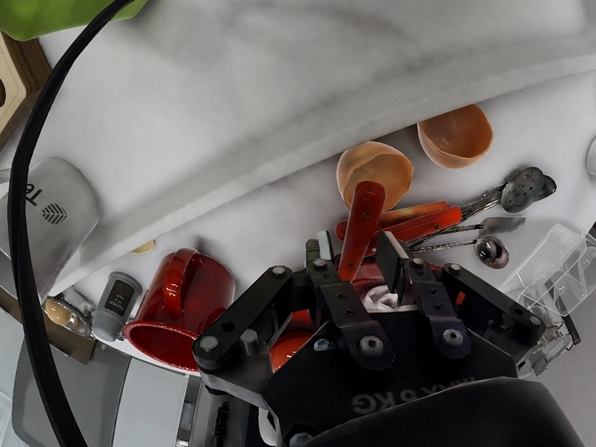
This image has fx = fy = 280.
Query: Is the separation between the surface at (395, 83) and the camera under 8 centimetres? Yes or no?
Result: No
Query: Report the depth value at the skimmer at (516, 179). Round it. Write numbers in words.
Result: Seventeen centimetres
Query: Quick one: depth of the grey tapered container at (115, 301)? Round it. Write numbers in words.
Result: Twenty-four centimetres
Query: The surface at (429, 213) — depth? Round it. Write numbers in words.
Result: Nineteen centimetres
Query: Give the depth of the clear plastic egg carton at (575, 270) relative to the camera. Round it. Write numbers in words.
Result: Twenty centimetres
